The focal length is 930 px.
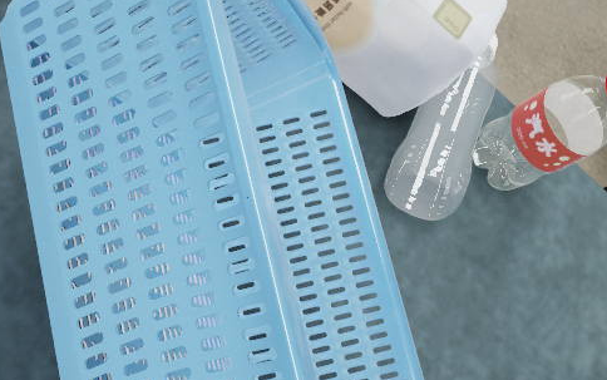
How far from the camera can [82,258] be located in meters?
0.38

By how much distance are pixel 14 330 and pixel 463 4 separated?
14.02 inches

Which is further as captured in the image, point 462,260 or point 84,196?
point 462,260

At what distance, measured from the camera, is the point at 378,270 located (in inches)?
20.76

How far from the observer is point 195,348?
30.8 centimetres

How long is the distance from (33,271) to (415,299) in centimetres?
27.5

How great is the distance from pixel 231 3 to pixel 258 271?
0.21 metres

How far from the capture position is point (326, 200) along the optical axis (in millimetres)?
540

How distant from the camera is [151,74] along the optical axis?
13.09 inches

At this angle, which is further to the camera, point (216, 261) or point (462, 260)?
point (462, 260)

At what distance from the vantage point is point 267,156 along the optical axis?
54.9 centimetres

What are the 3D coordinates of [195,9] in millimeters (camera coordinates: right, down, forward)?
(-38, -64, 329)

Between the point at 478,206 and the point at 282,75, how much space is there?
24.4cm

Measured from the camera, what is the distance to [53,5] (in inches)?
14.14

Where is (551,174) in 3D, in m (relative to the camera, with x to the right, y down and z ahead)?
(0.208, -0.012, 0.789)

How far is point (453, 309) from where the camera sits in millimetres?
679

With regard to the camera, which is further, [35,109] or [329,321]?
[329,321]

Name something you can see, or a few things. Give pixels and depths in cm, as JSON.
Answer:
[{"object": "blue basket", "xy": [276, 87], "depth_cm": 55.6}, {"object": "clear soda bottle", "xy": [573, 104], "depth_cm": 66.2}]
